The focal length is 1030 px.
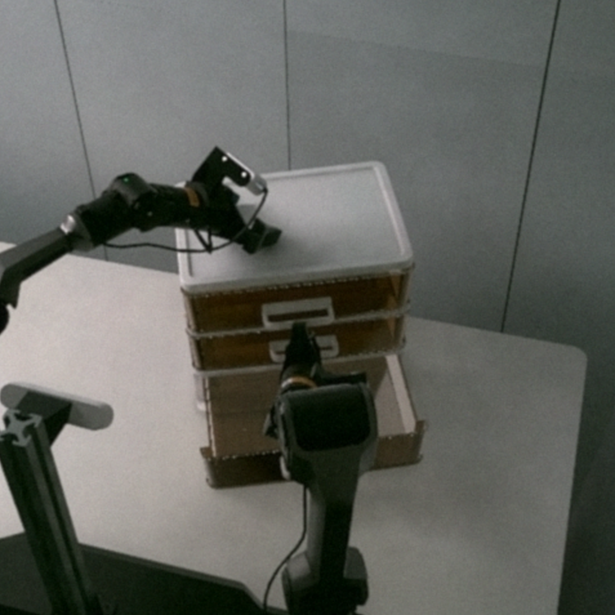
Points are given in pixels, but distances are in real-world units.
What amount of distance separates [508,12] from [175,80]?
57.0 cm

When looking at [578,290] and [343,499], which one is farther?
[578,290]

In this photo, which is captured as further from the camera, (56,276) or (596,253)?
(56,276)

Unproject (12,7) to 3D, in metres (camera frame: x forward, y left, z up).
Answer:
(1.734, 0.494, 0.502)

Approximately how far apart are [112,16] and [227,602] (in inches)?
49.41

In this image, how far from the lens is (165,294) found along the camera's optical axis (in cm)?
184.2

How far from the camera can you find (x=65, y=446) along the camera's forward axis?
1606 millimetres

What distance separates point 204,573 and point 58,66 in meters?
0.913

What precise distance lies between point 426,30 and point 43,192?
2.846 ft

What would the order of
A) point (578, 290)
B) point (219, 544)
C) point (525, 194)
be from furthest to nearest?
point (578, 290)
point (525, 194)
point (219, 544)

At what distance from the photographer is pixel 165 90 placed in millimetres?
1759

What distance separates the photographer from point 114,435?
1.620 metres

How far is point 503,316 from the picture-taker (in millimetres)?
1891

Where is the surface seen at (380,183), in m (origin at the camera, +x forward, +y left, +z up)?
(1.598, -0.113, 0.191)

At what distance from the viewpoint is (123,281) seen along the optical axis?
186.7cm

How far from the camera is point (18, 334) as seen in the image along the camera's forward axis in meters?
1.777

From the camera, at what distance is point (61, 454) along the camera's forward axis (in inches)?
62.79

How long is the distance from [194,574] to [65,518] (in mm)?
359

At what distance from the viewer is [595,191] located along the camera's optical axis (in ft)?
5.396

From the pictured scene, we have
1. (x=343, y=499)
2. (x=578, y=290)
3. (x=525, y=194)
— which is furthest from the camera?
(x=578, y=290)

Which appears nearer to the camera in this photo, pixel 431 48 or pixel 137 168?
pixel 431 48

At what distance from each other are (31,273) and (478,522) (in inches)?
28.63

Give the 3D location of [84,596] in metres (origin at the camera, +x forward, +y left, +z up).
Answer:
(1.283, 0.282, -0.365)
